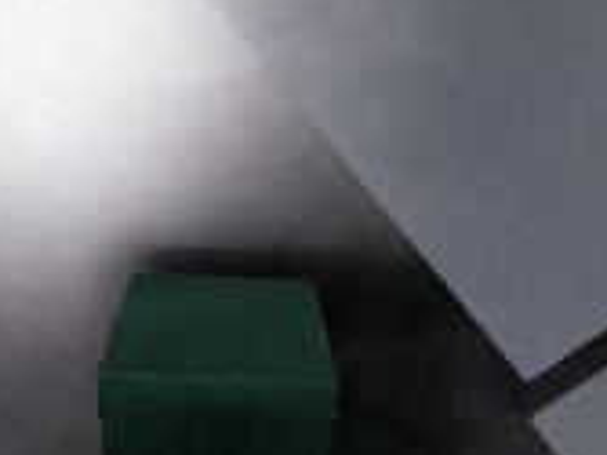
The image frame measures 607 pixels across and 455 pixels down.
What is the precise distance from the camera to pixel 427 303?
0.12 metres

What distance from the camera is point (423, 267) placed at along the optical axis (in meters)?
0.12

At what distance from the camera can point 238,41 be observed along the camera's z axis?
4.02 inches

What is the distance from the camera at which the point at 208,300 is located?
9.9cm

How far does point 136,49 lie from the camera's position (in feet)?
0.33

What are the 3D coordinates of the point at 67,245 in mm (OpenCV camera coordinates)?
(-42, 4, 110)

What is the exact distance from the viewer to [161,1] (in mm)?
99

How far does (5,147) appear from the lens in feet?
0.34

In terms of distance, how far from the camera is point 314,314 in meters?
0.10

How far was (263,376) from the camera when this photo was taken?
8.1 centimetres
